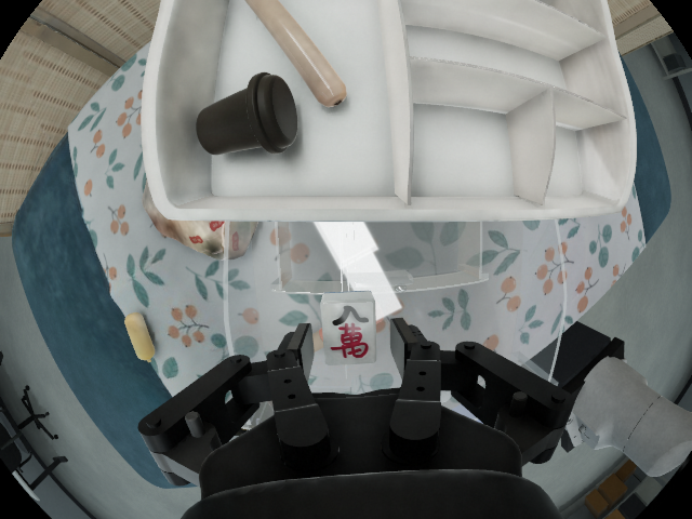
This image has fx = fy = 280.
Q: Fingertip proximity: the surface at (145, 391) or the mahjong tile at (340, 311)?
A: The mahjong tile at (340, 311).
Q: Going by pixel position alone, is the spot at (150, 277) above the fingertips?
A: Yes.
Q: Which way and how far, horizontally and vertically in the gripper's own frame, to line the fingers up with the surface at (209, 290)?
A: 16.9 cm left / 1.4 cm down.
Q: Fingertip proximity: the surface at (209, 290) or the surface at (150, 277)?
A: The surface at (209, 290).
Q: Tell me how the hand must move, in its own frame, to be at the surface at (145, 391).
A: 33.2 cm left / 19.5 cm down / 15.8 cm forward.
